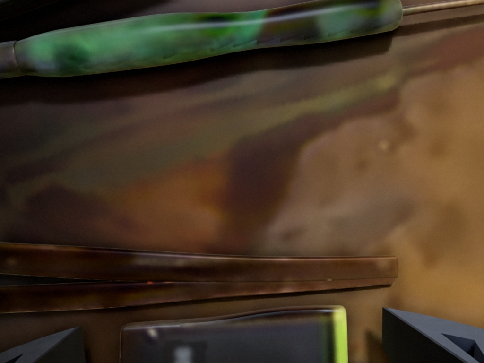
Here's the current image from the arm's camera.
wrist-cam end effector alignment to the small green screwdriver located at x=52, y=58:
40 mm left / 69 mm up
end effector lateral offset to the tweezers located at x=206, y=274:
7 mm left
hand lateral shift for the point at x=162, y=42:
16 mm left
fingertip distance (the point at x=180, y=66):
73 mm
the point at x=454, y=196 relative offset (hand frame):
57 mm right / 35 mm up / 17 mm forward
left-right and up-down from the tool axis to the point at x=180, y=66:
13 mm left / 68 mm up
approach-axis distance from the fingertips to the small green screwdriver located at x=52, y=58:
13 mm
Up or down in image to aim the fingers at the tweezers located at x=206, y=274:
up
